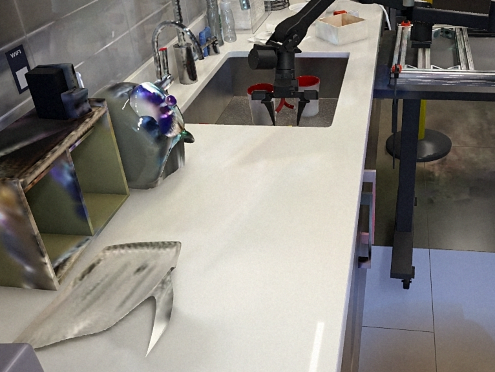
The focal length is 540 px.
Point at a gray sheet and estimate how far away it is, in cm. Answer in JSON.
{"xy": [104, 276], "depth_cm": 86.3}
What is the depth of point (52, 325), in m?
0.778
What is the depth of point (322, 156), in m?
1.177
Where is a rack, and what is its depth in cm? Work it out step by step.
Location: (60, 206)
Edges: (50, 119), (50, 290)
Size in the image = 290 - 119 = 171 px
Real size ≈ 28.3 cm
Distance = focal length · real size / size in the image = 540 · 28.3 / 171 = 89.4 cm
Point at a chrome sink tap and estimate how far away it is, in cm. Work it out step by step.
Location: (188, 66)
Edges: (184, 46), (191, 84)
Size in the image = √((191 - 184)² + (84 - 46)²) = 39 px
Real size ≈ 11.1 cm
Distance = focal length · real size / size in the image = 540 · 11.1 / 39 = 153.7 cm
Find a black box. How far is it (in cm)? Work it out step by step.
Location: (60, 99)
Edges: (50, 64), (68, 118)
Size in the image = √((68 - 50)² + (118 - 64)²) = 57 px
Real size ≈ 9.5 cm
Distance = focal length · real size / size in the image = 540 · 9.5 / 57 = 90.0 cm
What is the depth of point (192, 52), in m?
1.558
